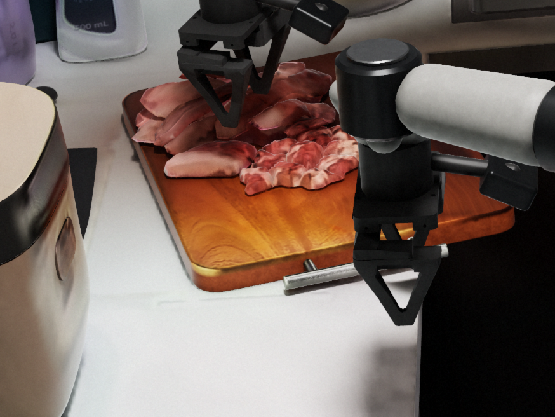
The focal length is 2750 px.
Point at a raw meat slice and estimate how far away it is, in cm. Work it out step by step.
Location: (190, 161)
Endpoints: (169, 160), (253, 158)
Size in pixels = √((253 − 169)² + (160 − 158)²) = 84 px
True size ≈ 7.9 cm
Depth = focal length × true size / size in pixels = 2750 × 7.9 / 84 = 258.6 cm
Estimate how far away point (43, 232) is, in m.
2.159
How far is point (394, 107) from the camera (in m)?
1.994
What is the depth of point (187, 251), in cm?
245.7
